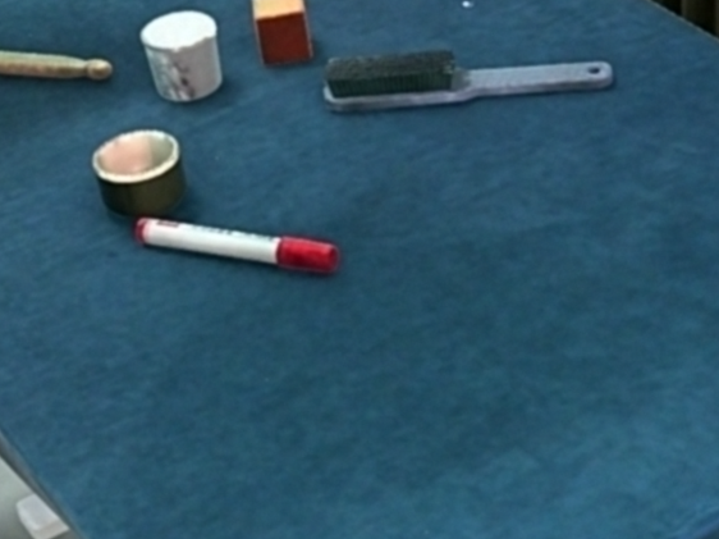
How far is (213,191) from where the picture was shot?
4.187 feet

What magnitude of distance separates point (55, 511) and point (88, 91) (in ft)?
1.377

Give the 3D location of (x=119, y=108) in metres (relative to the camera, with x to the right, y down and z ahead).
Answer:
(-0.178, -0.120, 1.385)

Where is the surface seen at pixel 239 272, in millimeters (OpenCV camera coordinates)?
(-77, 2, 1195)

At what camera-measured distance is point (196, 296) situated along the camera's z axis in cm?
117.9

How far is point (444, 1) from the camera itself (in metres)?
1.454

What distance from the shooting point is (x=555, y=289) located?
3.721 ft

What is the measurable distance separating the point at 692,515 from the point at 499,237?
28.6 centimetres

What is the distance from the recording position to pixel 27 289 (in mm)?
1210

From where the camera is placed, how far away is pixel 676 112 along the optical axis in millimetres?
1281

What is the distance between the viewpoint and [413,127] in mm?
1309

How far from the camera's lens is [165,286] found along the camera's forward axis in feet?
3.913

